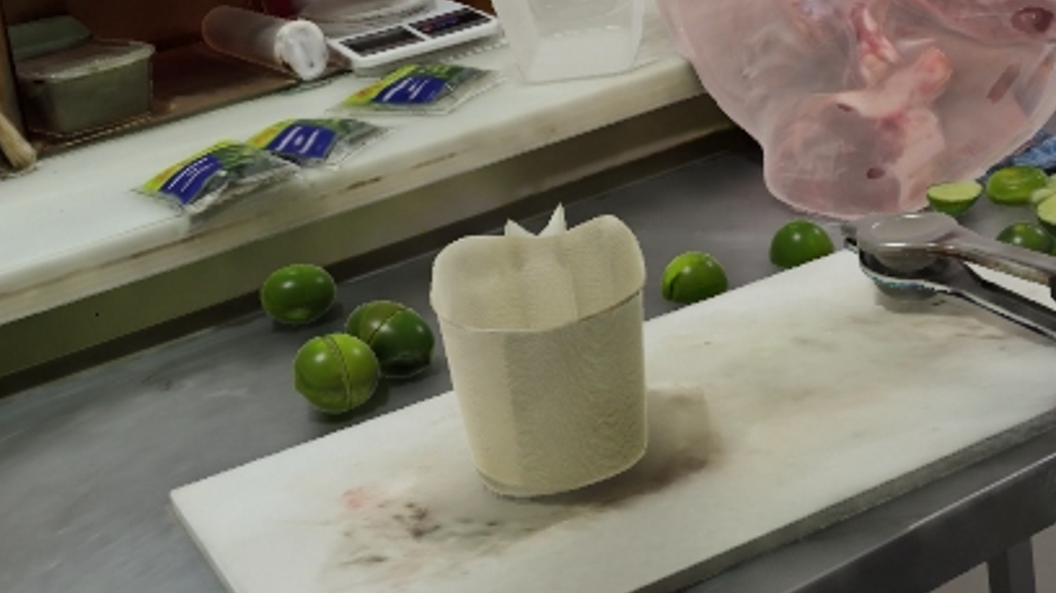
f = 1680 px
(1) How wide is the cream container near (526,299), so I know how far to open the claw? (in meters) Reply in plain English.
Solution: The cream container near (526,299) has a width of 0.11m.
(2) Tell me the actual length of the cream container near (526,299). (in meters) Reply in plain English.
Solution: The real-world length of the cream container near (526,299) comes to approximately 0.16m.
(3) Need depth of the empty clear plastic container near (588,14) from the camera. (in meters) Reply in plain English.
Solution: From the lens, the empty clear plastic container near (588,14) is about 1.47m away.
(4) What distance separates the cream container near (526,299) from the white roll near (278,40)? (in meters) Reply in plain English.
Solution: Going straight from the cream container near (526,299) to the white roll near (278,40) covers 0.66m.
(5) How far back from the lens is the white roll near (278,40)? (in meters) Reply in plain English.
Solution: The depth of the white roll near (278,40) is 1.60m.
